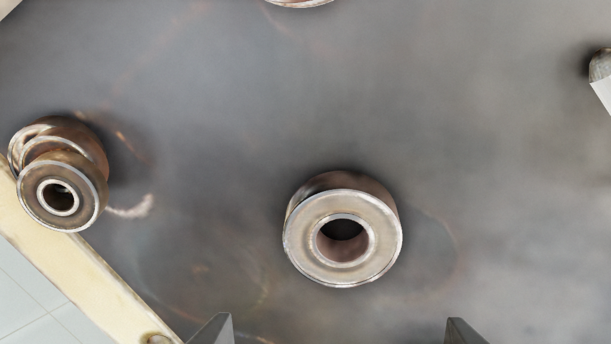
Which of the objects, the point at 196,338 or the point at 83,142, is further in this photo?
the point at 83,142

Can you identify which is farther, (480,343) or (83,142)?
(83,142)

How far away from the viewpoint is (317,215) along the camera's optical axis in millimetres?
137

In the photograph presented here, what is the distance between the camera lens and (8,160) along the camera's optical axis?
0.453 ft

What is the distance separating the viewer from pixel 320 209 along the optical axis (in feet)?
0.445

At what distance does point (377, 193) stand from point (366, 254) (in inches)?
0.74

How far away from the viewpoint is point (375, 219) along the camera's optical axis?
136mm

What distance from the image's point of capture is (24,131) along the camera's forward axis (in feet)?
0.439

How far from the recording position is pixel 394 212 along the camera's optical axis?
136mm

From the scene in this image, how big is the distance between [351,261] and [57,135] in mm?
88

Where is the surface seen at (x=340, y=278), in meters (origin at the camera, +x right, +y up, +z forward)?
(0.010, -0.032, 0.146)

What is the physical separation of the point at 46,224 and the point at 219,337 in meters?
0.066

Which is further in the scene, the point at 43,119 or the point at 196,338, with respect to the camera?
the point at 43,119

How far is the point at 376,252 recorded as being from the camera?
0.141 m

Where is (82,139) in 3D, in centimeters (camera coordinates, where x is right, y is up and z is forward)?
(-6.0, 0.9, 13.0)

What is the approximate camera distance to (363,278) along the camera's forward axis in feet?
0.478
